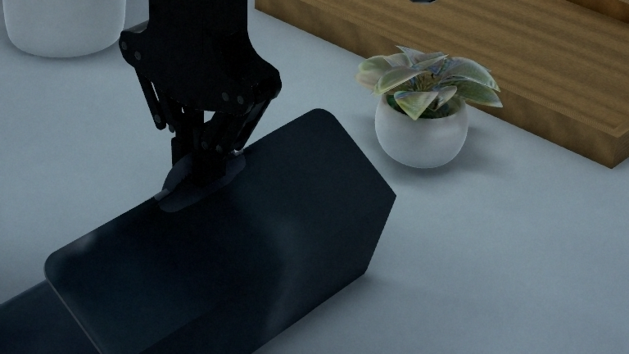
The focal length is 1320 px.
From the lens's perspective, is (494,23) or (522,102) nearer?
(522,102)

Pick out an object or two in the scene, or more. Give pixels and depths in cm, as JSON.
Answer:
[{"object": "small potted plant", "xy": [423, 120], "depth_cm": 86.0}, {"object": "wooden tray", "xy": [602, 146], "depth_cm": 89.7}]

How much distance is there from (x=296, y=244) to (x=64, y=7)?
0.37 meters

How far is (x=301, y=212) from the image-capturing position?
0.70 metres

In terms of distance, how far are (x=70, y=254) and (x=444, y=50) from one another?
0.47 m

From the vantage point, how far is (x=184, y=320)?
25.00 inches

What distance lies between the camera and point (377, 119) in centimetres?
88.5

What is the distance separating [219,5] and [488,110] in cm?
38.5

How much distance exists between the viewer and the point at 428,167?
882 millimetres

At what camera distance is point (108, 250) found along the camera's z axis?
0.64 m

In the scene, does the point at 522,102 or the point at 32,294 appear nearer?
the point at 32,294

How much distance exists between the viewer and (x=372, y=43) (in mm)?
1008

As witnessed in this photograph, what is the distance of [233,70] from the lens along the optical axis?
2.094ft

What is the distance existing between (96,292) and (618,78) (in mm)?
517

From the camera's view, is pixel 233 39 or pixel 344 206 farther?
pixel 344 206

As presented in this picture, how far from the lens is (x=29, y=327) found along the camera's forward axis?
72.8cm

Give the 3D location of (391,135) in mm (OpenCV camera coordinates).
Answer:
(51, -27, 872)

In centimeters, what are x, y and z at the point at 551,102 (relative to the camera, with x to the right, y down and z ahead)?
(17.2, -5.5, 95.9)
